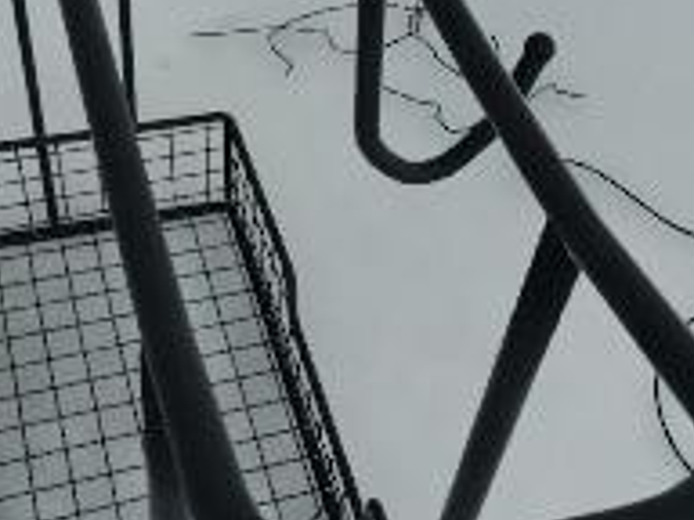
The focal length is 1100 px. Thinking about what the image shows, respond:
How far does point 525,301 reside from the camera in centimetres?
9.7

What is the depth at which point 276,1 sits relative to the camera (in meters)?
0.575

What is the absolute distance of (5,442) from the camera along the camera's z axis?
1.341 ft

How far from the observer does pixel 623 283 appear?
8.1 cm

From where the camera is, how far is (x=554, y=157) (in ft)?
0.302

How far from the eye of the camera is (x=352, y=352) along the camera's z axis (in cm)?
45.1

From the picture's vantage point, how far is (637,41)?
0.594 metres

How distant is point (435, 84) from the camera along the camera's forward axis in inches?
21.76
